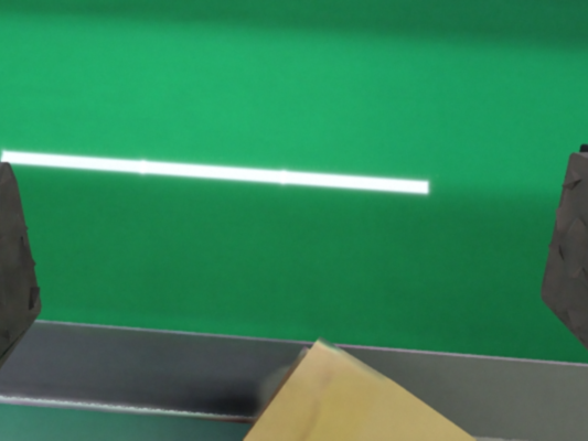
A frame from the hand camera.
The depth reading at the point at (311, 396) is two hundred sixteen millimetres.
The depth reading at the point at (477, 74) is three hundred forty-seven millimetres.
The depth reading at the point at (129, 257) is two hundred ninety-four millimetres.
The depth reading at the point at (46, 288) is two hundred eighty-six millimetres.
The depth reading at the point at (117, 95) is three hundred thirty-four millimetres.
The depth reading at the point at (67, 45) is three hundred forty-eight millimetres.
